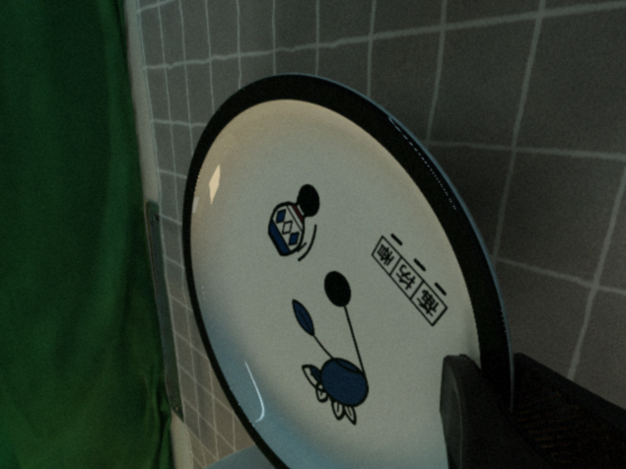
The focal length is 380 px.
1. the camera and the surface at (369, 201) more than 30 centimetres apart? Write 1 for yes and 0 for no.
0
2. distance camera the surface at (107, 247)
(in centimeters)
43.2 centimetres
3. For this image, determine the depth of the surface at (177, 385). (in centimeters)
49.2 centimetres
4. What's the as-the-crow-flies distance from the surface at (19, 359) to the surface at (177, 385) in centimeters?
16.9 centimetres
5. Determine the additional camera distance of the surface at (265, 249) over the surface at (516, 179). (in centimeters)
4.2 centimetres
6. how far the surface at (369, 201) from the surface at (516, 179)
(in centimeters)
6.5 centimetres
